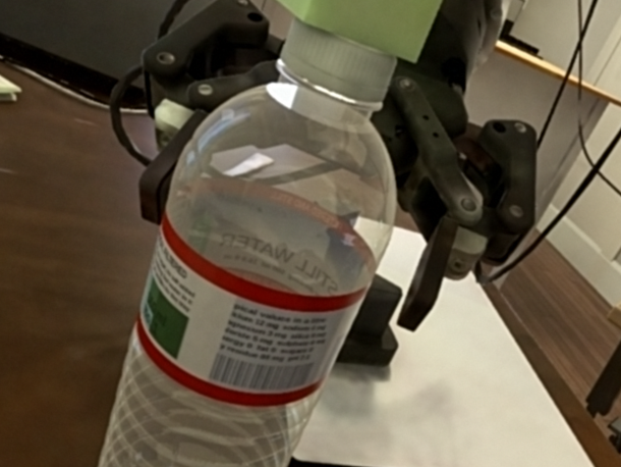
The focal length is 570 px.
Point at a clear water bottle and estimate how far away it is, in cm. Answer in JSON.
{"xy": [242, 218], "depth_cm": 13.4}
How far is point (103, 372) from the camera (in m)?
0.275
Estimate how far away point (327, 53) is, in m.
0.132
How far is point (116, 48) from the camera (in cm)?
59.3
